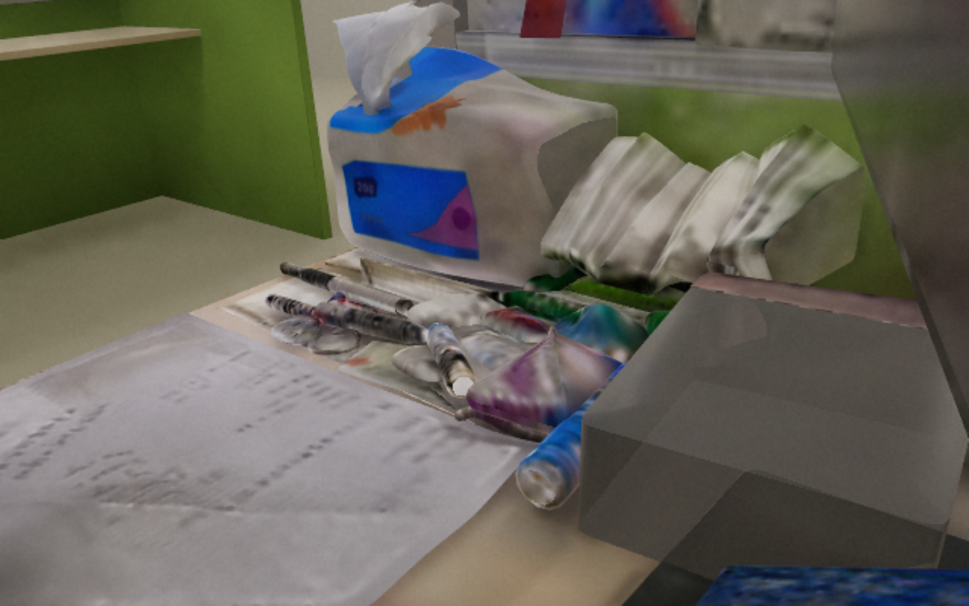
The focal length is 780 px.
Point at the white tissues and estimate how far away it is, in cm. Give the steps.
Position in the image: (650, 231)
Opposite edges: (555, 218), (862, 203)
Apparent size = sqrt((862 - 555)**2 + (218 - 203)**2) = 307 px
Actual size ~ 17.8 cm
Depth = focal length * actual size / apparent size = 780 * 17.8 / 307 = 45.2 cm
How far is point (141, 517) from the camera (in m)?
0.34
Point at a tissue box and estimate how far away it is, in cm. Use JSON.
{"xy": [441, 152], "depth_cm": 52.1}
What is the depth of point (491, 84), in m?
0.55
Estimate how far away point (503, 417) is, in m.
0.38
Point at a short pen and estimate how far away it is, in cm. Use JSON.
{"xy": [295, 308], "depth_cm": 52.0}
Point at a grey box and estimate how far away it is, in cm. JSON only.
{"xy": [732, 452], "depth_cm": 27.4}
